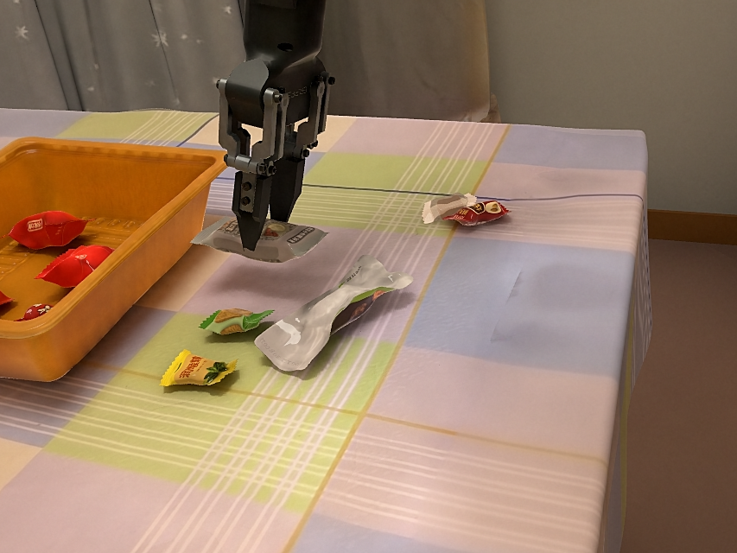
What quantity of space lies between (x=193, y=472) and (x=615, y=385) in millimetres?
237

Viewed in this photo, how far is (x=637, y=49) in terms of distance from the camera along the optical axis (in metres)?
1.819

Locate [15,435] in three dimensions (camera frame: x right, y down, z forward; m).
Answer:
(-0.202, 0.091, 0.461)

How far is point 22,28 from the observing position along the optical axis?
1.165m

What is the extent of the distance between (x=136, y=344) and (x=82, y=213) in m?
0.214

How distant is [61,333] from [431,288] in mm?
238

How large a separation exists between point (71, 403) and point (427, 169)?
1.228 feet

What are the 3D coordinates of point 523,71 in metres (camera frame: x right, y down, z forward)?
(0.380, -0.503, 1.936)

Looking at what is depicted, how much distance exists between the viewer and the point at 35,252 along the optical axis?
644 mm

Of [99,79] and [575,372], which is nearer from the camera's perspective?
[575,372]

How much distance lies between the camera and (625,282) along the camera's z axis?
52.5 centimetres

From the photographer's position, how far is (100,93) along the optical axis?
4.741 feet

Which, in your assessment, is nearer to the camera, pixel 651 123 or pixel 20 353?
pixel 20 353

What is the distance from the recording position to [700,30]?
175.3cm

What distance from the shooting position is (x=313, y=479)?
40.3 centimetres

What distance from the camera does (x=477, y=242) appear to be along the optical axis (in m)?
0.593

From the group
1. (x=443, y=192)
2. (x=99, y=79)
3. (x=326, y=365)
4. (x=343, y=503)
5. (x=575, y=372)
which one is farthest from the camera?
(x=99, y=79)
